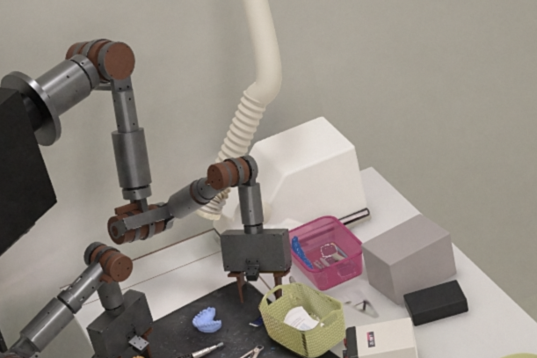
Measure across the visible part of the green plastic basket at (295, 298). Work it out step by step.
Real size ≈ 14.0 cm
Edge pixels: (288, 348), (317, 290)
Size in pixels = √((317 − 288)² + (348 − 290)²) = 65 px
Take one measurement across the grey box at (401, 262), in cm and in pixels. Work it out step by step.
Real size ≈ 20.6 cm
Edge pixels: (368, 280), (450, 237)
Size in pixels = √((450 − 368)² + (280 − 237)²) = 93 px
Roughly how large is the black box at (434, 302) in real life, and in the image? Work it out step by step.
Real size ≈ 12.6 cm
Edge pixels: (406, 311), (464, 294)
Size in pixels = √((464 − 406)² + (311 − 294)²) = 60 px
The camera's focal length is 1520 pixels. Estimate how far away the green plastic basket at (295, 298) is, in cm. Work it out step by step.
Distance from the camera = focal length × real size ÷ size in pixels = 1520 × 14.0 ÷ 65 = 327.4 cm
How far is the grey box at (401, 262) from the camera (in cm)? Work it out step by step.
Distance from the camera = focal length × real size ÷ size in pixels = 1520 × 20.6 ÷ 93 = 336.7 cm
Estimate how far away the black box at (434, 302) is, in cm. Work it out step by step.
Distance from the camera = focal length × real size ÷ size in pixels = 1520 × 12.6 ÷ 60 = 319.2 cm
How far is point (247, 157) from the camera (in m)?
3.229
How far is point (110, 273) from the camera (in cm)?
303.4
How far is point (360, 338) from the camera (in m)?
3.075
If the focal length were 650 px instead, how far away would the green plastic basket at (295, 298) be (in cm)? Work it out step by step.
Distance from the camera = focal length × real size ÷ size in pixels = 650 × 14.0 ÷ 65 = 140.0 cm
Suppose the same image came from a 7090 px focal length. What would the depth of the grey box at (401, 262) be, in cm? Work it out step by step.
Distance from the camera = focal length × real size ÷ size in pixels = 7090 × 20.6 ÷ 93 = 1570.5 cm
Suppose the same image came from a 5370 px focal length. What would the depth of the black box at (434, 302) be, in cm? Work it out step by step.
Distance from the camera = focal length × real size ÷ size in pixels = 5370 × 12.6 ÷ 60 = 1127.7 cm
